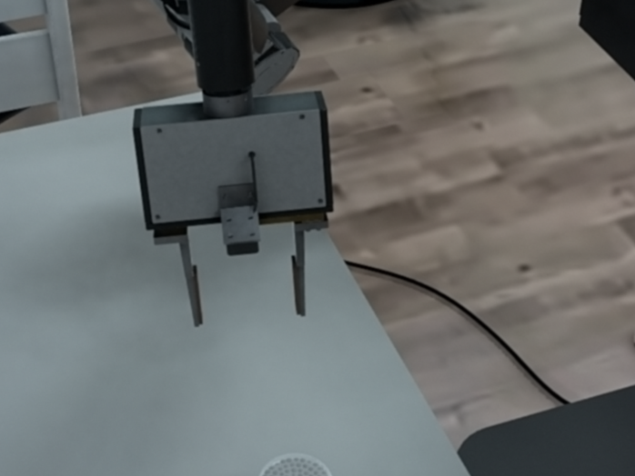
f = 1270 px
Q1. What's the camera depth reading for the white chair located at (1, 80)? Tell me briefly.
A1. It's about 161.8 cm away.

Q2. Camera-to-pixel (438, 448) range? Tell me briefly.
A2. I'd say 106.3 cm.

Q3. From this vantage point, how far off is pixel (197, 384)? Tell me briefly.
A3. Estimated at 110.8 cm.

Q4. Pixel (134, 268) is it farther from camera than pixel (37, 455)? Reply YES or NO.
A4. YES

